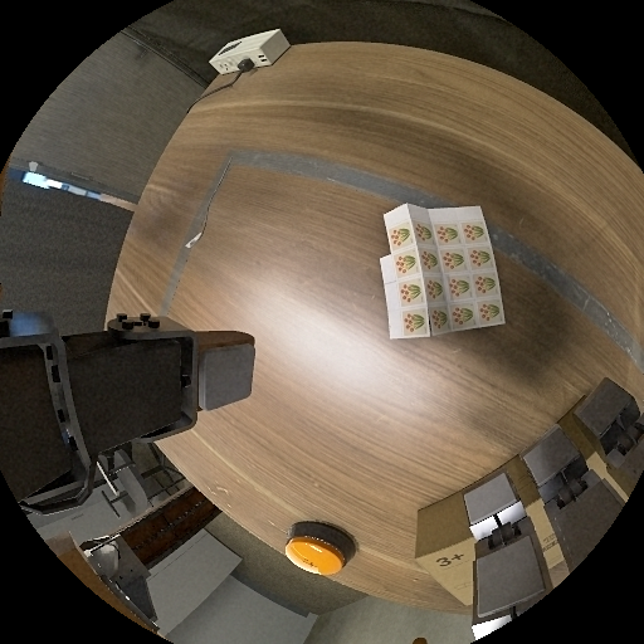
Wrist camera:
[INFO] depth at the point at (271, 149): 22.9 cm
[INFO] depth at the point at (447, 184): 17.2 cm
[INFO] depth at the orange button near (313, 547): 18.3 cm
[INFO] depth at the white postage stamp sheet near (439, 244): 17.1 cm
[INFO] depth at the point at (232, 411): 24.9 cm
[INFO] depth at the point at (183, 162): 28.4 cm
